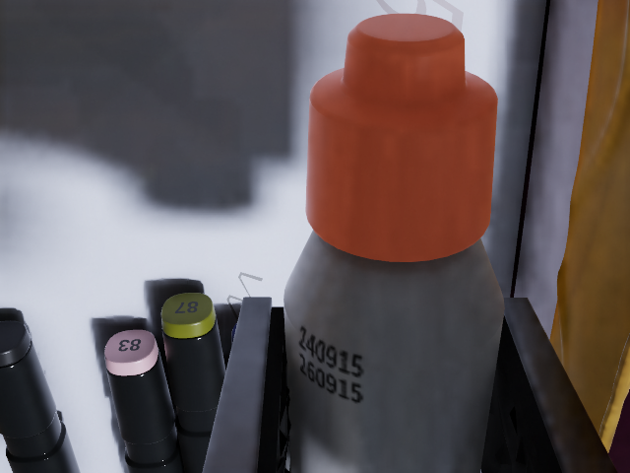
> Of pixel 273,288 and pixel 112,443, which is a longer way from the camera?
pixel 112,443
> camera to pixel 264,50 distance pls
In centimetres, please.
~14.7 centimetres
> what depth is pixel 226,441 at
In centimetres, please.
~8.2 centimetres
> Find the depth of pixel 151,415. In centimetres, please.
~18.1 centimetres
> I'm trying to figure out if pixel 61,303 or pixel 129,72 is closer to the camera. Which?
pixel 129,72
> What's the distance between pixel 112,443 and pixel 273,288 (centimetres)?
~7.0 centimetres
